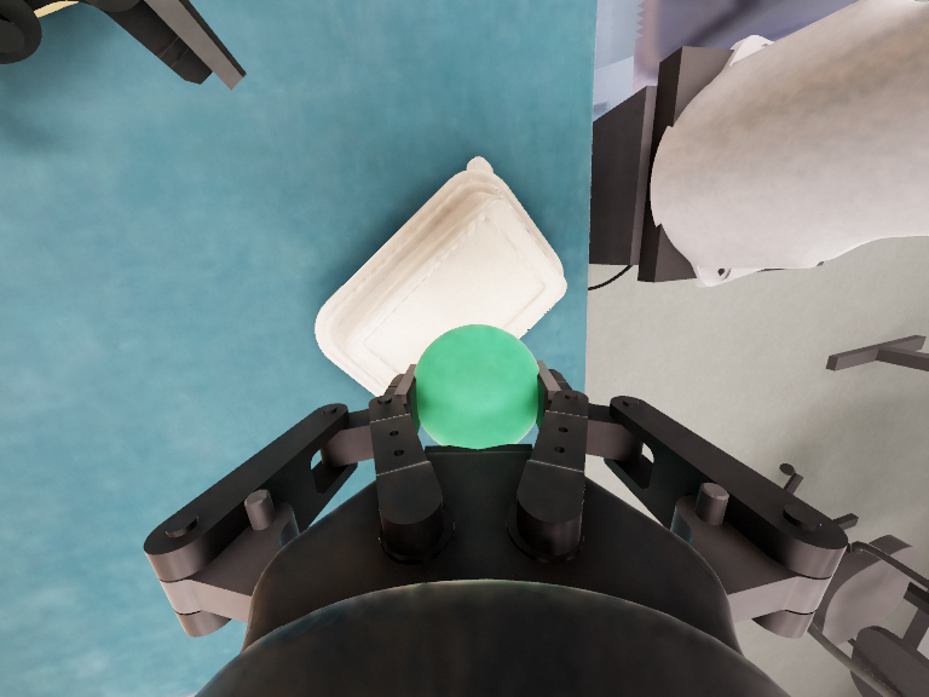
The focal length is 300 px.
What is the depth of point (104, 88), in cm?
17.6
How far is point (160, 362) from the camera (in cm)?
22.2
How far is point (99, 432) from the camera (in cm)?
22.6
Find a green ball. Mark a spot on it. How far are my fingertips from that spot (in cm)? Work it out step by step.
Where the fingertips would meet: at (476, 383), depth ≈ 15.3 cm
Green ball: at (480, 366), depth ≈ 11.9 cm
Forward = object depth - fingertip depth = 11.9 - 15.3 = -3.4 cm
Right of the fingertips ≈ 0.0 cm
Down from the fingertips ≈ -1.0 cm
Straight-line distance = √(forward² + right² + down²) = √((-3.4)² + 0.0² + (-1.0)²) = 3.5 cm
